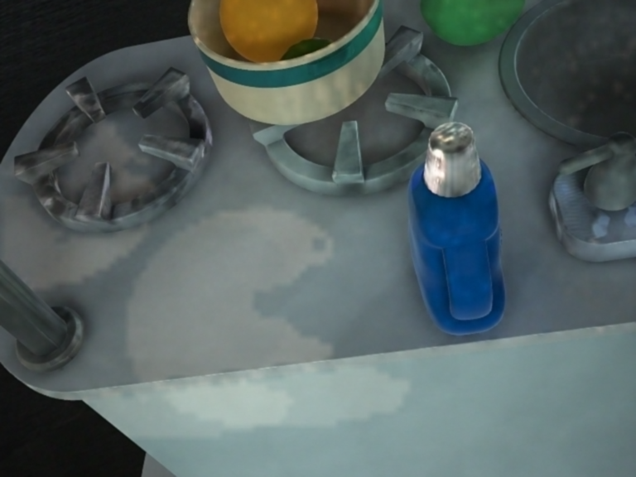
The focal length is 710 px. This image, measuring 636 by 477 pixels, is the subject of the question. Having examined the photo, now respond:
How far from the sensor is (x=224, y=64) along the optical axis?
1.381ft

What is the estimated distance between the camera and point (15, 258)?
0.48m

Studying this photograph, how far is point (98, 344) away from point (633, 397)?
1.126ft

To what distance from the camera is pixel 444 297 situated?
0.36 m

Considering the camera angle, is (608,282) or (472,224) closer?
(472,224)

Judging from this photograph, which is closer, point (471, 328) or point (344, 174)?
point (471, 328)

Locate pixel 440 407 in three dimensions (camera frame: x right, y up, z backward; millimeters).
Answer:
(80, -111, -462)

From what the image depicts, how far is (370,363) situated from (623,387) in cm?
17.3

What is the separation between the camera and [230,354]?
1.334 ft

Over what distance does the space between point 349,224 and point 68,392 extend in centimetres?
19.5

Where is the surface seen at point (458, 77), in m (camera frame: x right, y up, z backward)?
(0.098, 0.113, -0.495)

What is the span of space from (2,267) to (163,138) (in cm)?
14.9

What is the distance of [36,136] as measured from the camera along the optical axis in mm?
543

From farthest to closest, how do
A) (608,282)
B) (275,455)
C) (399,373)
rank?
(275,455) > (399,373) > (608,282)

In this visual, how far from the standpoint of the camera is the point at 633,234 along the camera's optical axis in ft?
1.25

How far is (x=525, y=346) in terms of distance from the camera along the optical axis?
0.39m

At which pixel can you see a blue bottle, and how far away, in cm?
(463, 301), 32.9 cm

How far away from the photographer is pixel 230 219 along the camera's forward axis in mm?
462
